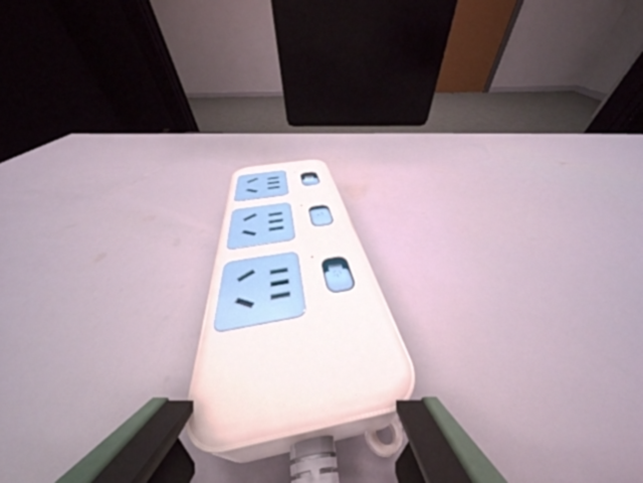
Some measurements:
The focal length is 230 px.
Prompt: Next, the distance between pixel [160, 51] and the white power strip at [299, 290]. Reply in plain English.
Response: Close to 1457mm.

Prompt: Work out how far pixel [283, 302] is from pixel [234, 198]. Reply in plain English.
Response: Just about 83mm.

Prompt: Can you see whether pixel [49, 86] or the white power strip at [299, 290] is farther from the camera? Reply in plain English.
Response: Pixel [49, 86] is the farther one.

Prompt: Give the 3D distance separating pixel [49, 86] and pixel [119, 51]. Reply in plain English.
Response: It comes to 432mm.

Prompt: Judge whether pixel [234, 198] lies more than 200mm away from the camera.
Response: No.

